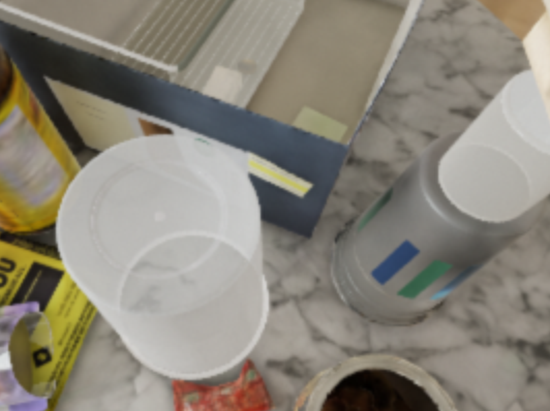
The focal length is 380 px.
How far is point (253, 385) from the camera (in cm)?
26.0
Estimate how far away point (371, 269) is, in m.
0.248
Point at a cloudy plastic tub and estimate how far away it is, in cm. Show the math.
Pixel: (147, 236)
Endpoints: (99, 313), (254, 190)
Size in the image = sqrt((254 - 99)^2 + (313 - 190)^2) = 198 px
Physical size ≈ 8.3 cm
Depth = focal length * physical size / size in the image = 380 * 8.3 / 198 = 15.9 cm
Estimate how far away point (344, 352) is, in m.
0.276
